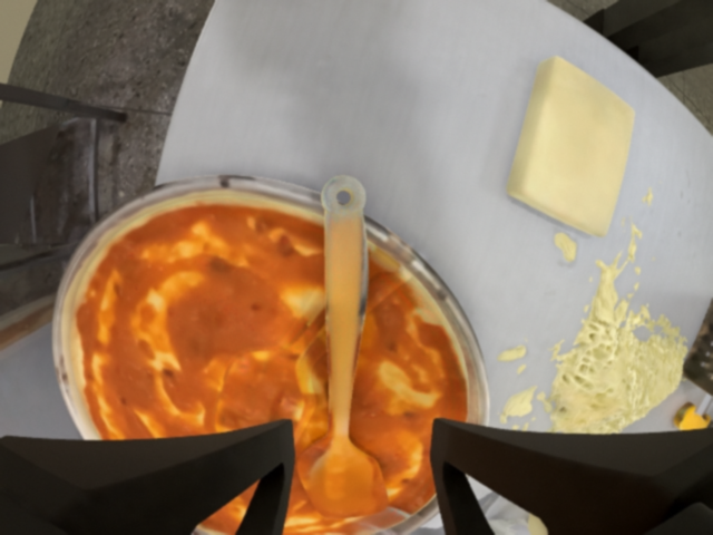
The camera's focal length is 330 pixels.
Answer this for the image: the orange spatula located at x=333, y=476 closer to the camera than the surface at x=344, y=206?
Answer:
No
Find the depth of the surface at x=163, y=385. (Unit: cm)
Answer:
21.0
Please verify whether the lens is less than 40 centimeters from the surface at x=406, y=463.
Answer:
Yes
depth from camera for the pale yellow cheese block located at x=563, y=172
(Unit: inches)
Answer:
6.6
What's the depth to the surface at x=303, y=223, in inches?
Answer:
7.0
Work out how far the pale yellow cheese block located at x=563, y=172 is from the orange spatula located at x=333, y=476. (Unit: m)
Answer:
0.260
